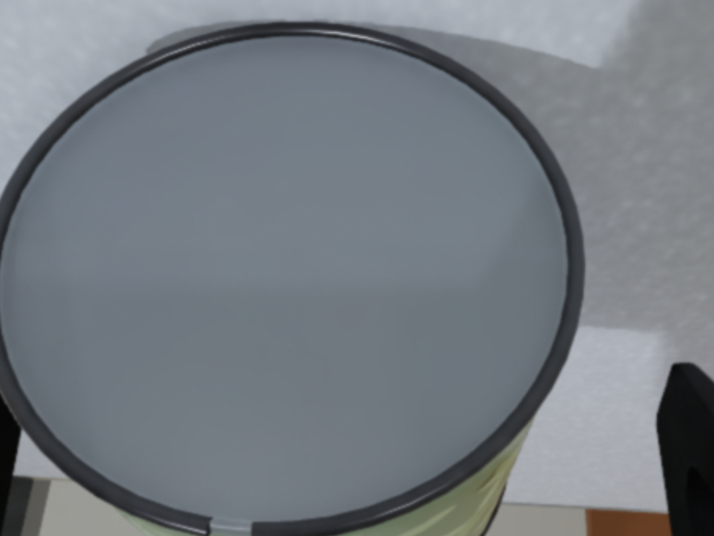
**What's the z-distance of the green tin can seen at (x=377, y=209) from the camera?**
4.5 inches

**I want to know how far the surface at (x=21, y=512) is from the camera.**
24.5 inches

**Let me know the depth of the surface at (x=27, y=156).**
4.6 inches

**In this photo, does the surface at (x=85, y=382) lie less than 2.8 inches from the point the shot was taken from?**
No

